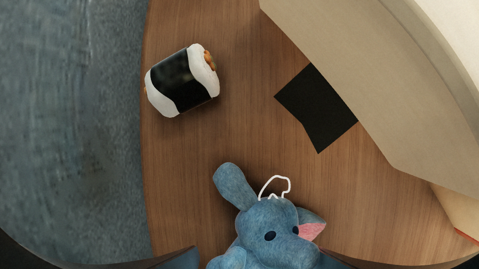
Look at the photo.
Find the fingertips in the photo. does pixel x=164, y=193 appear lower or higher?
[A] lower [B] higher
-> B
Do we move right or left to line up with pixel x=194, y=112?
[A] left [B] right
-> A
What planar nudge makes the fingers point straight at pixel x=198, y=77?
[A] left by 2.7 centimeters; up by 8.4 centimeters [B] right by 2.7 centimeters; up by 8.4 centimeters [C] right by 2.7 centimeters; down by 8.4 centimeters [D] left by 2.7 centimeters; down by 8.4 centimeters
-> A
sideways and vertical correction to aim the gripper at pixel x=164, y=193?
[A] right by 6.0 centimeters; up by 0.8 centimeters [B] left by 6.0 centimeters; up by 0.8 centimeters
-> B
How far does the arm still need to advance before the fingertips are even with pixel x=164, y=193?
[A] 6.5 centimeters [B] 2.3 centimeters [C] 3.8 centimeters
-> C
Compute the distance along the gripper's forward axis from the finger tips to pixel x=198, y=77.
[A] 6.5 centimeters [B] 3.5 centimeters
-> B
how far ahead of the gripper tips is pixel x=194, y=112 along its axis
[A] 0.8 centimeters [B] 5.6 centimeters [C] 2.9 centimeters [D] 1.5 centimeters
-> B
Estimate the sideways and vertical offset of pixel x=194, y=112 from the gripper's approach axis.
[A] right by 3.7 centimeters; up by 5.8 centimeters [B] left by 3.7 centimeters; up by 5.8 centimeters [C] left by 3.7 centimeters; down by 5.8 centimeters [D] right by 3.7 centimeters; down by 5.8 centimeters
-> B
